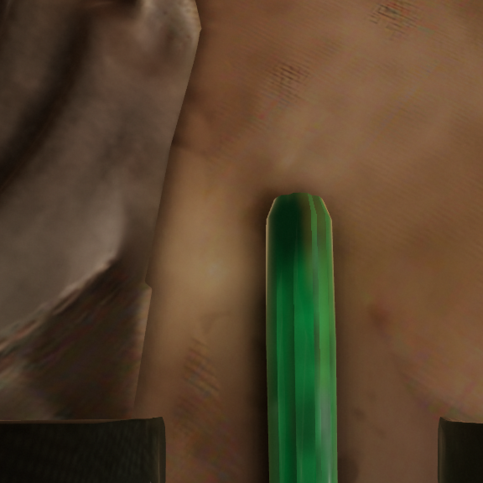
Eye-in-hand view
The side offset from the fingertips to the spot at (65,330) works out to 6.0 cm left.
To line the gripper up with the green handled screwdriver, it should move 0.1 cm left and 0.4 cm up.
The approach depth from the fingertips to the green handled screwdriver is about 2.9 cm.
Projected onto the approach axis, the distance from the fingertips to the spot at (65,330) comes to 4.0 cm.
